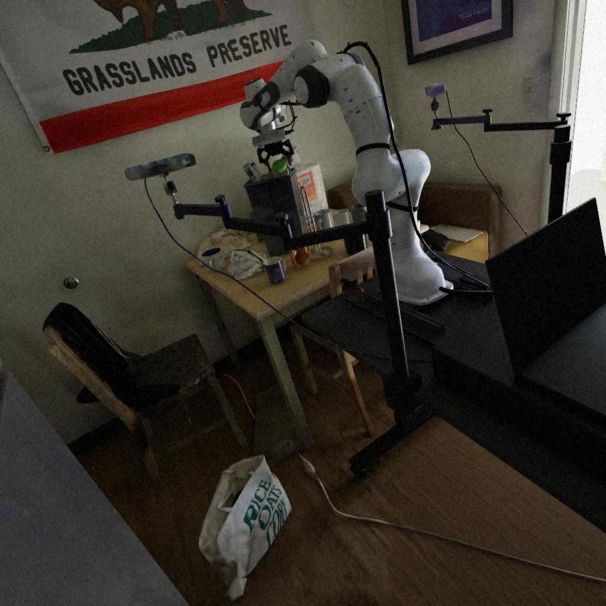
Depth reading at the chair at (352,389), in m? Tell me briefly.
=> About 1.67 m.
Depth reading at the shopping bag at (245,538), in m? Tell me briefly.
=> About 1.33 m.
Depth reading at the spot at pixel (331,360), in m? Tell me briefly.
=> About 2.30 m.
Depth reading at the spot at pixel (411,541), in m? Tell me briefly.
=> About 1.33 m.
